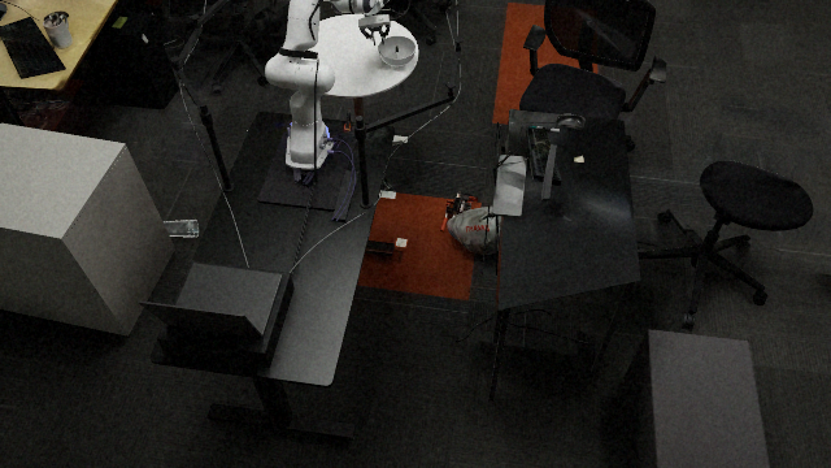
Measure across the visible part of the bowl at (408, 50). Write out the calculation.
True size ≈ 16.9 cm
Opposite edges: (378, 50), (415, 50)
Size in the image = 415 - 378 = 37 px
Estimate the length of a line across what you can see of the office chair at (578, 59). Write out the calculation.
True size ≈ 65.2 cm
Opposite edges: (529, 59), (663, 59)
Size in the image = 663 - 529 = 134 px
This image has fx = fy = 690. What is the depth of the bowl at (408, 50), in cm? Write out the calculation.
Depth = focal length * true size / size in the image = 690 * 16.9 / 37 = 315.2 cm
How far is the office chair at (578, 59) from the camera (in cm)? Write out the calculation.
Depth = focal length * true size / size in the image = 690 * 65.2 / 134 = 335.7 cm
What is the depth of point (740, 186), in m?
2.975
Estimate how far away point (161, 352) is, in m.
2.214
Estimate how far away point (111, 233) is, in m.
2.825
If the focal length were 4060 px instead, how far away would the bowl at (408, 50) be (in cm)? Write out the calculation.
Depth = focal length * true size / size in the image = 4060 * 16.9 / 37 = 1854.4 cm
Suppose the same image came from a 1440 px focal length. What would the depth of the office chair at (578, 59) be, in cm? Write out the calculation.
Depth = focal length * true size / size in the image = 1440 * 65.2 / 134 = 700.7 cm
